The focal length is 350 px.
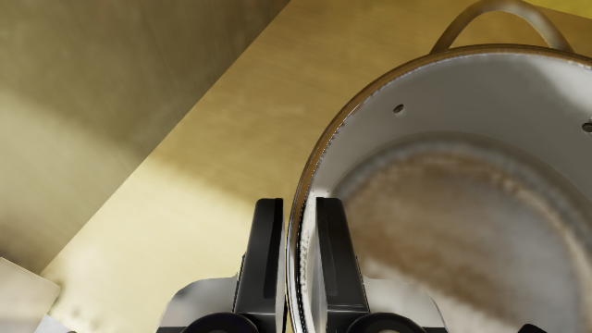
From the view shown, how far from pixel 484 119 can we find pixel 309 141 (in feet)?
0.37

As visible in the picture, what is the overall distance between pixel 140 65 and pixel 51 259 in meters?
0.11

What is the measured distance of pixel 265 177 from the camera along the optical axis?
213 millimetres

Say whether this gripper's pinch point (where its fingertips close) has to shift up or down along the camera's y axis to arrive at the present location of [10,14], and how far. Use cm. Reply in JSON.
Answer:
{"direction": "up", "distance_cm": 7.2}

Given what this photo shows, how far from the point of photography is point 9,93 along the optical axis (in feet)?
0.44

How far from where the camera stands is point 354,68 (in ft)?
0.88

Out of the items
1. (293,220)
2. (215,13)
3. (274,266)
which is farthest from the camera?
(215,13)

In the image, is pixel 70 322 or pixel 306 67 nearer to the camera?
pixel 70 322

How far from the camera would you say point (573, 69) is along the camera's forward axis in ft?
0.35

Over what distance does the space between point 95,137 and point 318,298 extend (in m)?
0.16

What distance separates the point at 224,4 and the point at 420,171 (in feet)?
0.56

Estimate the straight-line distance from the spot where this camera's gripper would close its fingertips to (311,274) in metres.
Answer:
0.05

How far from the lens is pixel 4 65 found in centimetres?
13.0

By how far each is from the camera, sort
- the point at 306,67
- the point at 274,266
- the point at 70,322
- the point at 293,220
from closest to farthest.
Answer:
the point at 274,266
the point at 293,220
the point at 70,322
the point at 306,67

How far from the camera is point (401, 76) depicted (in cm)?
10.2

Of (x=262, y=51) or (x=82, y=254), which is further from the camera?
(x=262, y=51)

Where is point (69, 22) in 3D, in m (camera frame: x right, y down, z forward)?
(-0.093, -0.059, 0.146)

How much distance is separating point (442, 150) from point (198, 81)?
16.5 centimetres

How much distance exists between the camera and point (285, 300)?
3.25 inches

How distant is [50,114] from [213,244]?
0.10 meters

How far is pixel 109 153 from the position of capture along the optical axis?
0.633ft

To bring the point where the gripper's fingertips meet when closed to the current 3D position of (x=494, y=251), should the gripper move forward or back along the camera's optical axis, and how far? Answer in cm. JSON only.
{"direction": "forward", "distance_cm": 5.2}

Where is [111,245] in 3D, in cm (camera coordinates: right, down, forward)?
(-9.9, 4.3, 19.0)

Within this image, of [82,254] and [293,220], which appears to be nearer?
[293,220]

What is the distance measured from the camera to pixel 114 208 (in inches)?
7.96

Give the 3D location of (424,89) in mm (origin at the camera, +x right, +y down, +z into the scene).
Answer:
(42, -25, 116)

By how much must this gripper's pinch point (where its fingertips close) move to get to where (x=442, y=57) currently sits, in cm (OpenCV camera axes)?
(4.3, -5.0, 1.2)
